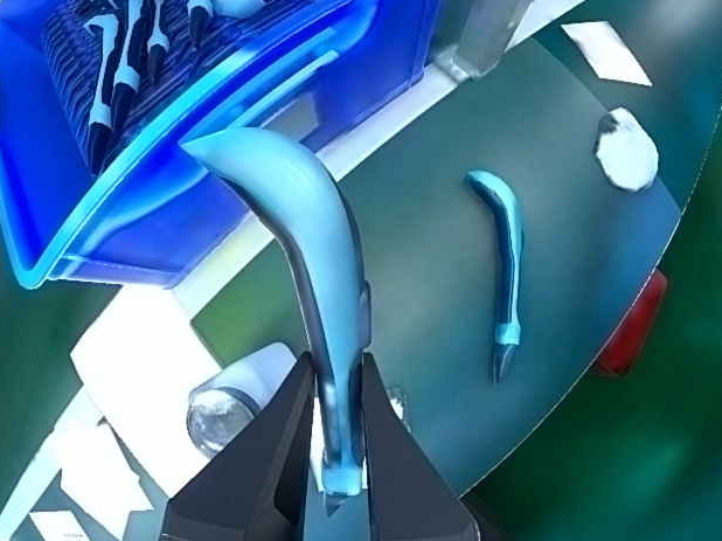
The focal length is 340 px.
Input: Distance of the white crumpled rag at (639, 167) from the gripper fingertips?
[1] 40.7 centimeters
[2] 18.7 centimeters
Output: 1
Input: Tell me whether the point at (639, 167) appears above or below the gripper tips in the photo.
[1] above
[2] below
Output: 1
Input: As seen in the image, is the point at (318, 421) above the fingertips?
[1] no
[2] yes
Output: 1
